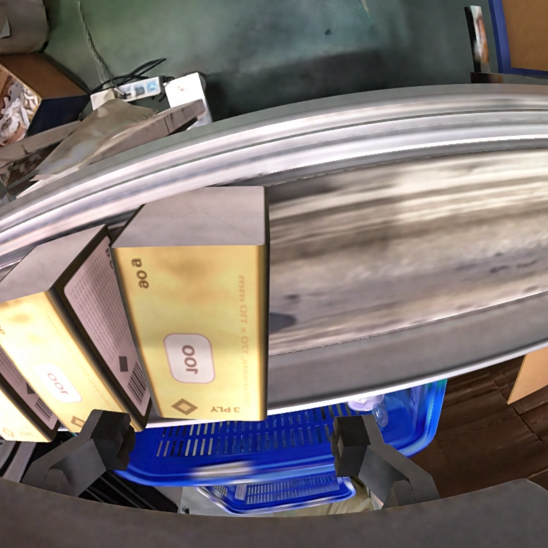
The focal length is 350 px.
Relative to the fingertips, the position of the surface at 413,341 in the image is higher.
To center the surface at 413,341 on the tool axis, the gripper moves 13 cm to the right and 4 cm down.
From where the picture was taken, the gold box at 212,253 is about 14 cm away.
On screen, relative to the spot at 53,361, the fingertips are lower.
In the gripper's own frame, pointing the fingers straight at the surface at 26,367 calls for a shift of 13 cm to the left and 2 cm down.
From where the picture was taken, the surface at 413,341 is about 26 cm away.
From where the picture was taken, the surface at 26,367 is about 18 cm away.
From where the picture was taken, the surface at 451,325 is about 26 cm away.
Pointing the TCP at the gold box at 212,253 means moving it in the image up.
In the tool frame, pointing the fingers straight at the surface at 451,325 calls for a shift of 17 cm to the right and 3 cm down.
